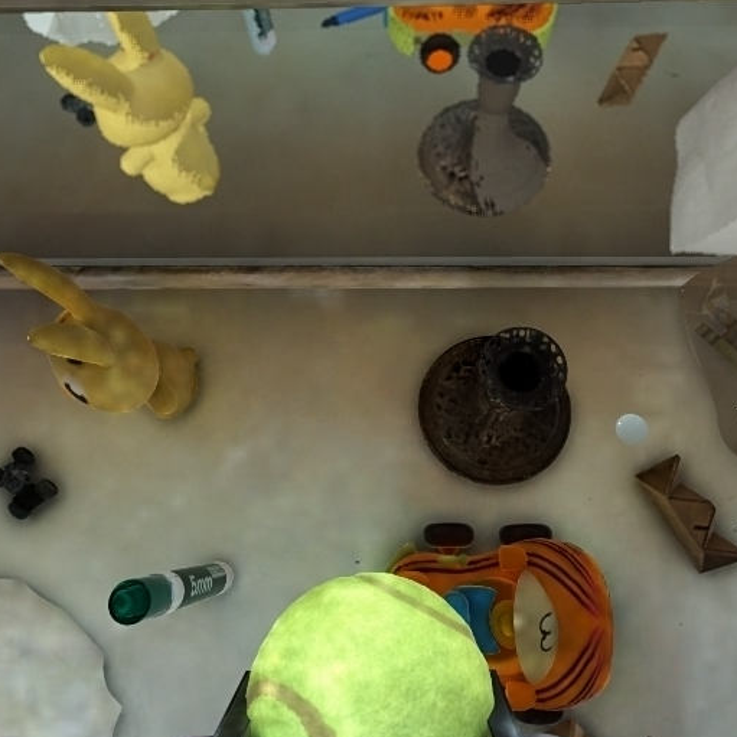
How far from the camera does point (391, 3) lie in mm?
188

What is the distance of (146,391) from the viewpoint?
0.290 metres

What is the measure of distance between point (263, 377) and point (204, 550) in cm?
11.0

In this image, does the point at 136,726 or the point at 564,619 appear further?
the point at 136,726

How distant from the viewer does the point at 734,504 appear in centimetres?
32.7

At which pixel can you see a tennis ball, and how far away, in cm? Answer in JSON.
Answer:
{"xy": [352, 693], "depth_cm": 12.1}

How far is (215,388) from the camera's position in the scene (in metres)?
0.365

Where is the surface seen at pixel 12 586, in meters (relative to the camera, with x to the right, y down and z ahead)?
(-0.205, 0.126, 0.331)

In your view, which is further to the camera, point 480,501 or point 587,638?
point 480,501

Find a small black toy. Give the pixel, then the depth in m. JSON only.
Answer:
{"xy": [19, 478], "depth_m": 0.338}

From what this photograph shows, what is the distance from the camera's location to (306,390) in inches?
14.22

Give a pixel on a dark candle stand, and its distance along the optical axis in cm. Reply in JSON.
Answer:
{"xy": [485, 405], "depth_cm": 31.7}

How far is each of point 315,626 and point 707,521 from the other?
0.262 meters

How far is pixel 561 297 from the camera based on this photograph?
1.213 ft

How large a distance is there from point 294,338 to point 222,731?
0.868 ft

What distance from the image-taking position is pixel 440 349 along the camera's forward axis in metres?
0.364

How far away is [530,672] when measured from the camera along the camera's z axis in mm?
249

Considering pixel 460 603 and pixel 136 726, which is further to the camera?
pixel 136 726

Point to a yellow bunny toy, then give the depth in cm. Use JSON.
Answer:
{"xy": [82, 346], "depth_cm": 24.5}

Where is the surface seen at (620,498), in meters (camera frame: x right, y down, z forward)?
(0.150, 0.077, 0.331)

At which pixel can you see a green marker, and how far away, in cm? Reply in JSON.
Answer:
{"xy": [185, 593], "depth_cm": 25.3}

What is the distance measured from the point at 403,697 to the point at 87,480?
11.55 inches
